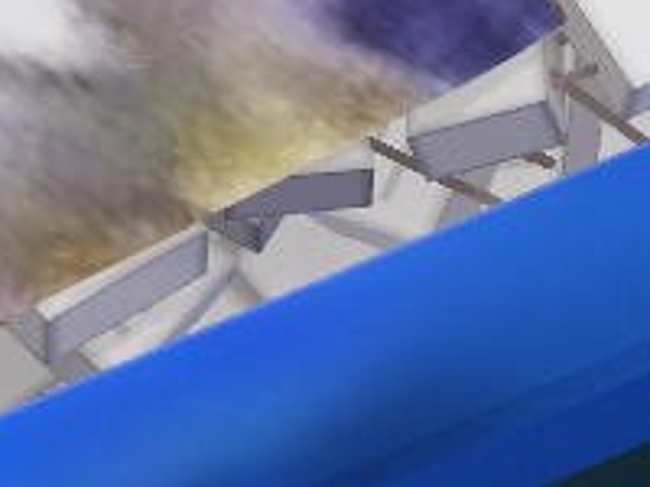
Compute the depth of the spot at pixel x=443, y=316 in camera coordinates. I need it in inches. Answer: Approximately 11.0 in.
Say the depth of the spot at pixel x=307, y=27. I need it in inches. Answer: 12.3 in, roughly.
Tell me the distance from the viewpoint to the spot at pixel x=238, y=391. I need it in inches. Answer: It's roughly 10.8 in from the lens.
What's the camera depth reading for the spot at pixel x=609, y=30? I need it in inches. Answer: It's 12.3 in away.
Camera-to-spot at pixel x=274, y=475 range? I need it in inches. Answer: Looks like 10.7 in.
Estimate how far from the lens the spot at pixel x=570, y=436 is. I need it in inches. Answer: It's 11.1 in away.
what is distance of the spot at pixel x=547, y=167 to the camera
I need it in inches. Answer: The camera is 12.6 in from the spot at pixel x=547, y=167.
